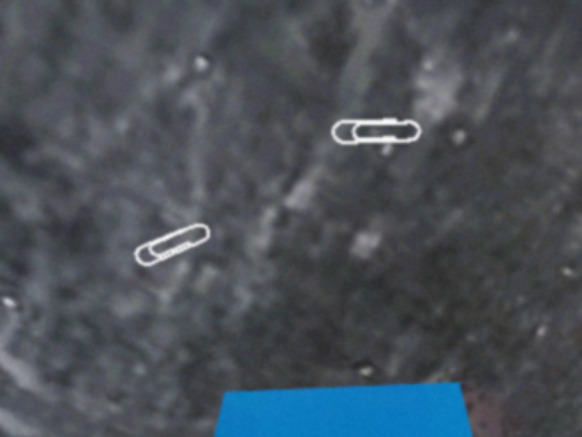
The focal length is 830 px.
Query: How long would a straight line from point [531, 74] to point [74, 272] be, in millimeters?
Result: About 165 mm.
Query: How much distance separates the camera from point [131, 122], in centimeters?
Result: About 27.0 cm.
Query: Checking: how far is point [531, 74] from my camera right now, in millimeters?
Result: About 254 mm.
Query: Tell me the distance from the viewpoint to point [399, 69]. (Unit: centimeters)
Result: About 25.7 cm.
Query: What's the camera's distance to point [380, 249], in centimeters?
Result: About 28.1 cm.
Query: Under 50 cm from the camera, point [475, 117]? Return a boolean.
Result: True
